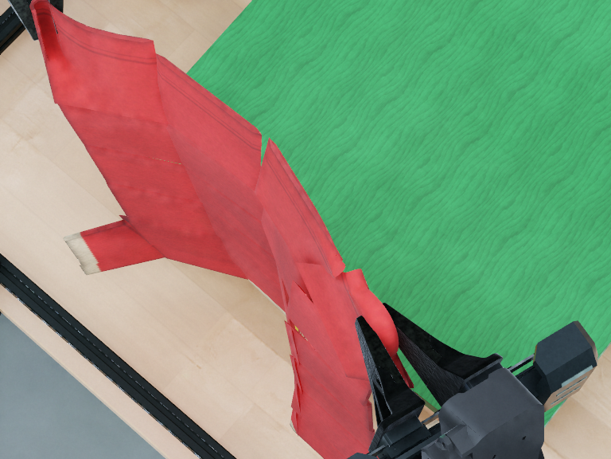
**Estimate how far from the lens the spot at pixel (x=353, y=125) is.**
Roughly 1.48 metres.

**Estimate how far from the lens the spot at pixel (x=396, y=58) is.**
Roughly 1.50 metres.

**Estimate how far from the lens the spot at pixel (x=286, y=186) is.**
Roughly 1.04 metres.

**Estimate how far from the lens the spot at pixel (x=155, y=112) is.**
Roughly 1.11 metres.

**Estimate how far from the lens the spot at pixel (x=535, y=101) is.**
Roughly 1.48 metres.

**Estimate how far from the lens the spot at pixel (x=435, y=96) is.**
Roughly 1.49 metres.

